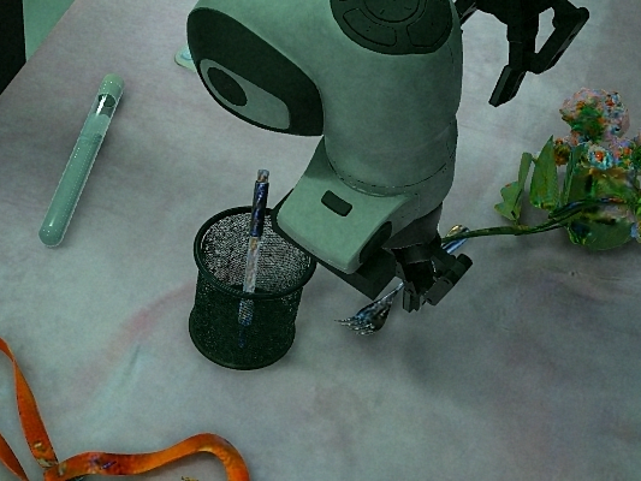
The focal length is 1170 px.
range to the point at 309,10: 672 millimeters.
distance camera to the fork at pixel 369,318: 951 millimeters.
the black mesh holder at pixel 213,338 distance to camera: 913 millimeters.
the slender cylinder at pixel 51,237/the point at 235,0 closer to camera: The point at 235,0.
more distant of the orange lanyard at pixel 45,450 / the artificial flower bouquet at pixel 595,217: The artificial flower bouquet.
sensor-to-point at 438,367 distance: 929 millimeters.
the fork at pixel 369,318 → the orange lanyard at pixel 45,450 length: 280 millimeters.
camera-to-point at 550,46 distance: 920 millimeters.
